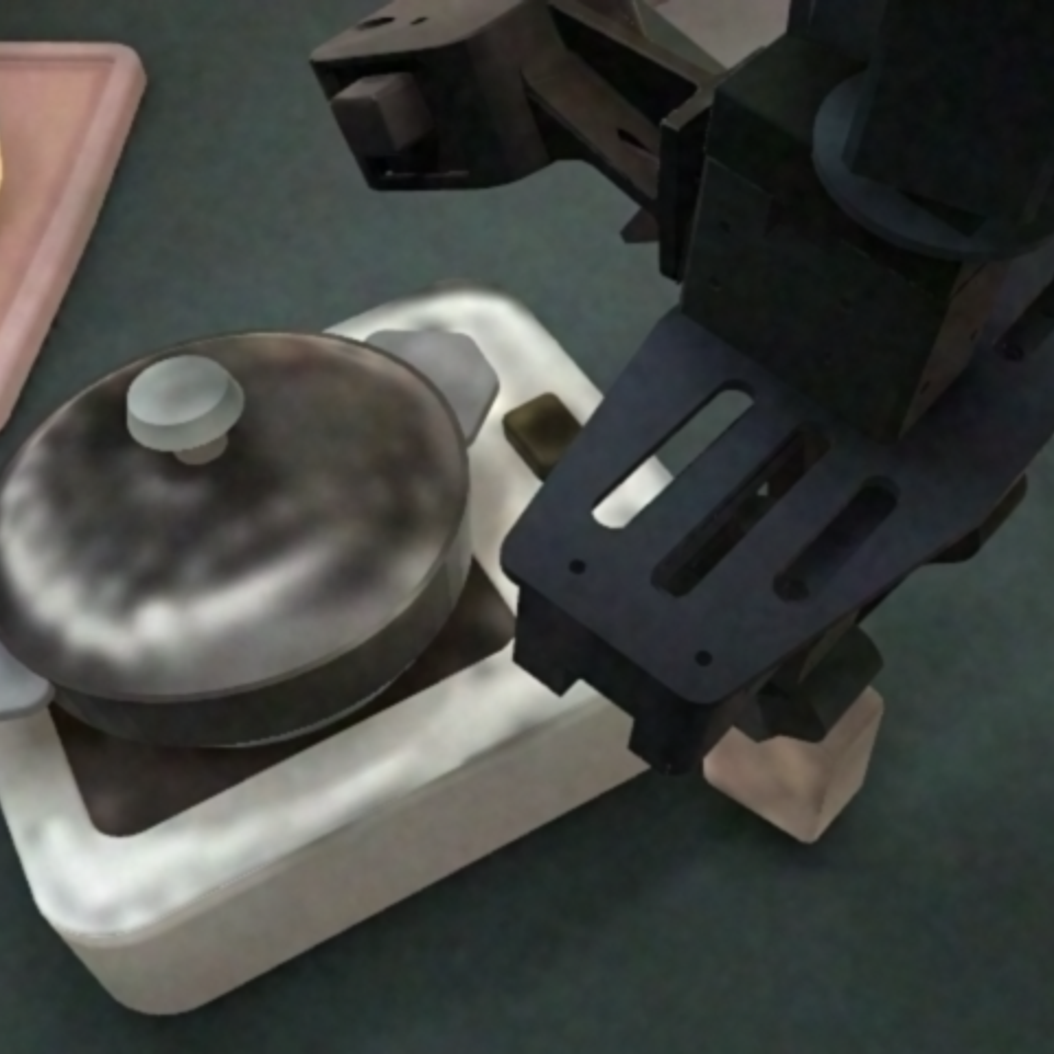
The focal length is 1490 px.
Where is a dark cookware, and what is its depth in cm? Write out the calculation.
Pixel: (213, 448)
Edges: (165, 351), (273, 675)
Apparent size = sqrt((273 - 165)**2 + (675 - 351)**2) = 342 px
Real size ~ 7.7 cm
Depth = focal length * real size / apparent size = 1490 * 7.7 / 342 = 33.5 cm
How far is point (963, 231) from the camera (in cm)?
21.0
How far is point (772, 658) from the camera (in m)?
0.22
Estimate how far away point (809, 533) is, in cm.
23.7
